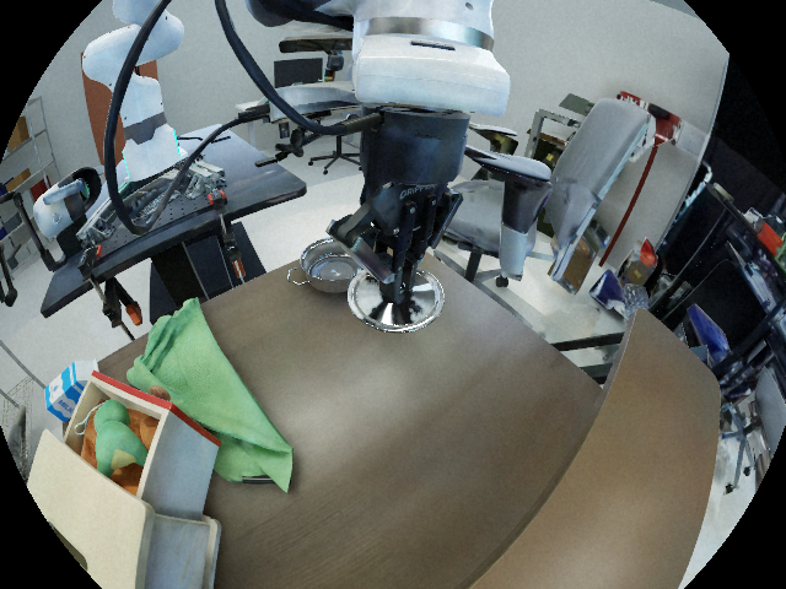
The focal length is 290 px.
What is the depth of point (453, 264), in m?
1.359
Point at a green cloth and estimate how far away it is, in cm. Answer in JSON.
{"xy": [247, 426], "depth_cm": 22.1}
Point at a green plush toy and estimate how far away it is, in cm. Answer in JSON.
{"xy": [116, 449], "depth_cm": 10.8}
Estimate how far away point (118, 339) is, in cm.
101.8
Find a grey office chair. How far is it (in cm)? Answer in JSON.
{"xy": [489, 204], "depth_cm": 102.2}
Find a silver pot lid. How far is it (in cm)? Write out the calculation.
Pixel: (377, 309)
Edges: (348, 304), (444, 297)
Size in the image = √((444 - 348)² + (304 - 297)²) = 96 px
Physical size ≈ 9.6 cm
Distance from the camera = focal length · physical size / size in the image = 290 · 9.6 / 96 = 29.0 cm
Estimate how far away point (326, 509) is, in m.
0.191
